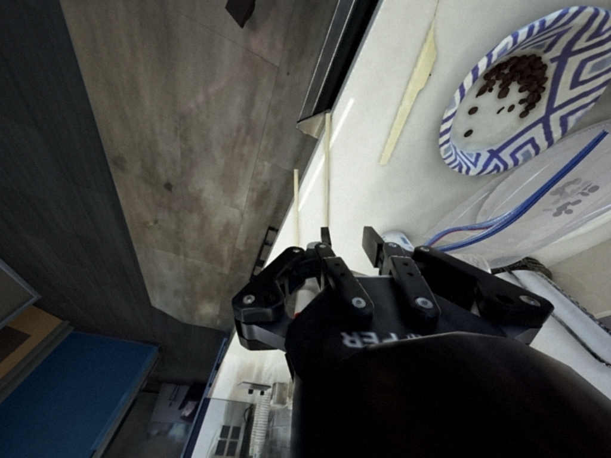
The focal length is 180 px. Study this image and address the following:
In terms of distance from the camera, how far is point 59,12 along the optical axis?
2.546 feet

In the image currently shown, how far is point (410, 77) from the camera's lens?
0.212 meters

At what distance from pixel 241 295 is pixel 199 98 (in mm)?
1253

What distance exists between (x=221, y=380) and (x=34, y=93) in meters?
2.178

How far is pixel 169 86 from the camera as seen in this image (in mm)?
921

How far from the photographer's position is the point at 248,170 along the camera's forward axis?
3.894ft

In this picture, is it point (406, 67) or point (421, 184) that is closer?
point (406, 67)

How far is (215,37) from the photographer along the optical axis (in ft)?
2.626

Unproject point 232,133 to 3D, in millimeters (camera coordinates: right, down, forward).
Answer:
(-433, -567, 1048)

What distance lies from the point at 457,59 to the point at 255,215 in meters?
1.356

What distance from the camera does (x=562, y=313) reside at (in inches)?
11.40

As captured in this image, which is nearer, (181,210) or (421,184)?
(421,184)

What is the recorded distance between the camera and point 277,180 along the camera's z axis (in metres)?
1.222

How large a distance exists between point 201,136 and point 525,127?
130.8 centimetres

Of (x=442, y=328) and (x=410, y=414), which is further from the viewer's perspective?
(x=442, y=328)

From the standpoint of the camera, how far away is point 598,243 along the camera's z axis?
1.163 feet

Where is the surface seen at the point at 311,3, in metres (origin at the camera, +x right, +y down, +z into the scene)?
(0.023, -0.921, 0.724)
